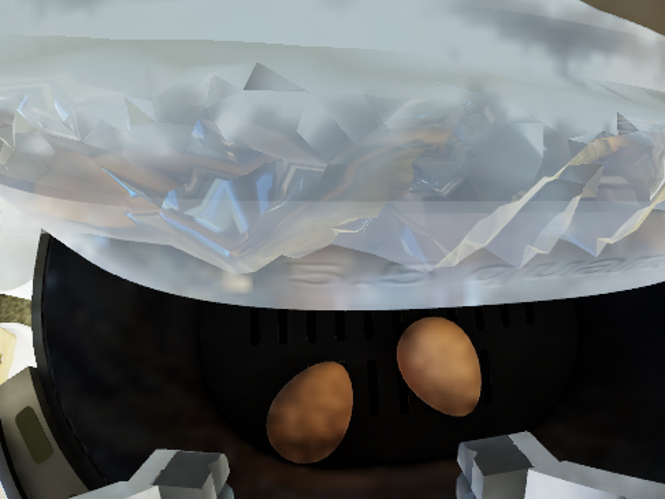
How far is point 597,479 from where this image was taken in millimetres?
54

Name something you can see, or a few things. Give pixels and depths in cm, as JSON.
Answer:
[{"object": "egg", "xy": [304, 427], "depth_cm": 17.4}]

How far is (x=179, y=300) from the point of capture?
0.689 ft

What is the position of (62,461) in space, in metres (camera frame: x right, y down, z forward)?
(-0.068, 0.053, 0.086)

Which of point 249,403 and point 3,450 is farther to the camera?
point 249,403

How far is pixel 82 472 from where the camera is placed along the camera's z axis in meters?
0.09

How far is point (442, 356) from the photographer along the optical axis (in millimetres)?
183

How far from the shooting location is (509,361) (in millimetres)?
215

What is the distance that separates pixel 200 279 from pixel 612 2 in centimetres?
6.9

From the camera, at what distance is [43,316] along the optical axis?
0.11 meters

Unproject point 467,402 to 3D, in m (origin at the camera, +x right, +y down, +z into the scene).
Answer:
(0.061, 0.069, 0.184)

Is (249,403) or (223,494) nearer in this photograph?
(223,494)

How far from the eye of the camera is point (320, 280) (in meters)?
0.07

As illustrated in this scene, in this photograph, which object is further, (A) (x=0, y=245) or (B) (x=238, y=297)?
(A) (x=0, y=245)

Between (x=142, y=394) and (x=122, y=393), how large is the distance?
0.01 meters

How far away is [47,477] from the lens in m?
0.09

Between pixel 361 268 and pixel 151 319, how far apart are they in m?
0.14

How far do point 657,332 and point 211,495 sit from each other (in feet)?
0.60
